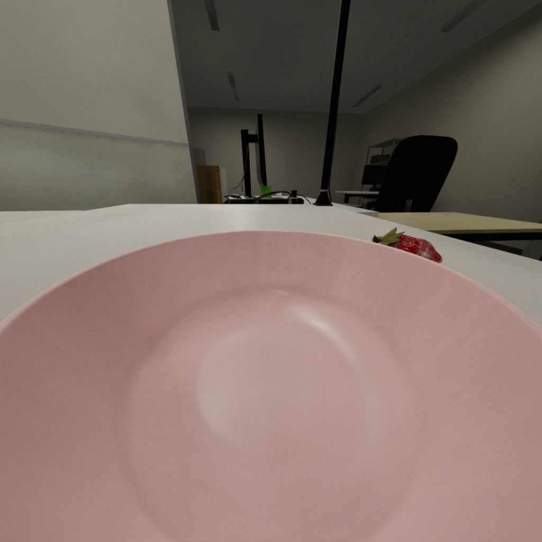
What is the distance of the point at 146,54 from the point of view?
92.6cm

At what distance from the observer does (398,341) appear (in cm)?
7.5

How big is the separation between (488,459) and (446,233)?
85.6 cm

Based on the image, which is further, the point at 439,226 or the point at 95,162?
the point at 95,162

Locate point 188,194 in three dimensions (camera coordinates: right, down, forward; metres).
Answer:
(-0.528, -0.487, 1.236)

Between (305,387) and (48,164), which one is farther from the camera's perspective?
(48,164)

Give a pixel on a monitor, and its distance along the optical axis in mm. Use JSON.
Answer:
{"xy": [247, 138], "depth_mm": 1057}

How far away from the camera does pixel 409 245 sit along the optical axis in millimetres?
174

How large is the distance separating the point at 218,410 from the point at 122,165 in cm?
132.7

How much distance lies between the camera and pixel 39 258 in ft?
0.67

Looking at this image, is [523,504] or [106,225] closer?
[523,504]

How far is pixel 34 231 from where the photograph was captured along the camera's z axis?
12.51 inches

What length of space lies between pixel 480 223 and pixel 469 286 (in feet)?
3.54

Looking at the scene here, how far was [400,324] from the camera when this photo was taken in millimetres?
76

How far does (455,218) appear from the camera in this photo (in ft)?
2.95

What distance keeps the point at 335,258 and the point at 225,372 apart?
0.251 ft

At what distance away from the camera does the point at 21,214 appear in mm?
495

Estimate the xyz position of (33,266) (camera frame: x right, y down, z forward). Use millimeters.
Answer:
(-227, -4, 185)
